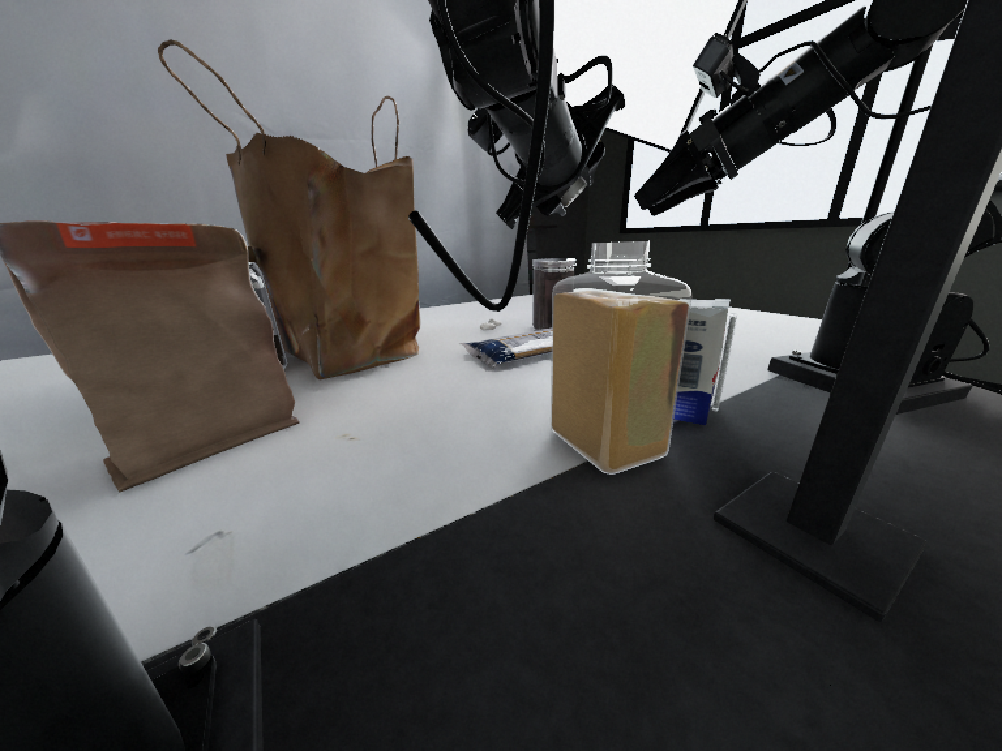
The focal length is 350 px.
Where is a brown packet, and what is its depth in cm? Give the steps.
Position in the image: (188, 395)
Opposite edges: (112, 221), (203, 458)
Size in the image = sqrt((203 - 112)**2 + (458 - 221)**2) = 254 px
Actual size ~ 17.5 cm
Depth = focal length * actual size / size in the image = 350 * 17.5 / 254 = 24.1 cm
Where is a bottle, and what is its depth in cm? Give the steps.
Position in the image: (619, 427)
Opposite edges: (619, 471), (623, 242)
Size in the image = sqrt((623 - 619)**2 + (471 - 242)**2) = 229 px
Actual size ~ 14.8 cm
Depth = focal length * actual size / size in the image = 350 * 14.8 / 229 = 22.6 cm
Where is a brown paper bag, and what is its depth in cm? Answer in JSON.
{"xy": [313, 269], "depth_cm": 39.6}
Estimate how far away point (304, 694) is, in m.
0.128
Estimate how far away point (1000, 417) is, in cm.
30.1
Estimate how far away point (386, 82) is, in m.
0.860
